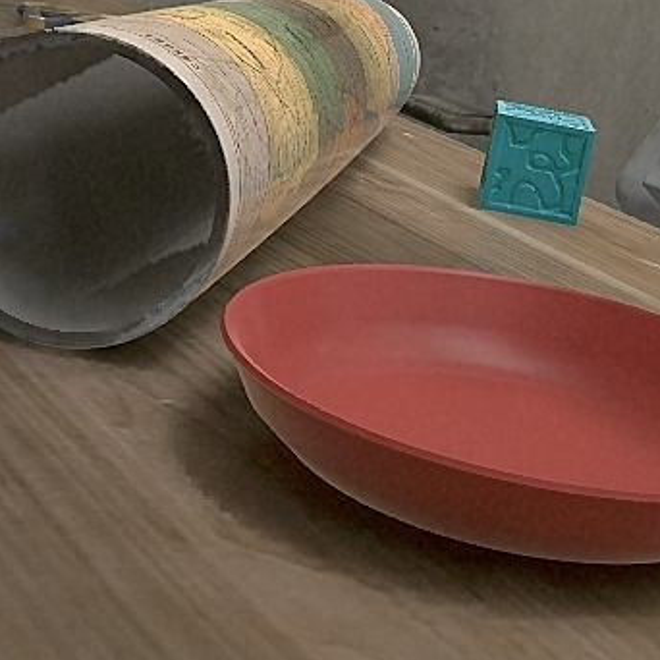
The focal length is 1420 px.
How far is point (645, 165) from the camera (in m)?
1.188
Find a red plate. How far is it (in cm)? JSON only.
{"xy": [603, 415], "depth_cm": 43.9}
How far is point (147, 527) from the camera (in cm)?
31.5
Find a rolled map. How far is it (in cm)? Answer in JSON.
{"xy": [157, 195], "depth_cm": 57.6}
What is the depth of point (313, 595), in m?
0.300
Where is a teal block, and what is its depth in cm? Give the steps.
Location: (554, 143)
Edges: (486, 153), (586, 173)
Size in the image = sqrt((586 - 486)^2 + (173 - 153)^2) = 102 px
Actual size ≈ 5.2 cm
Depth = focal length * actual size / size in the image = 1420 * 5.2 / 102 = 72.4 cm
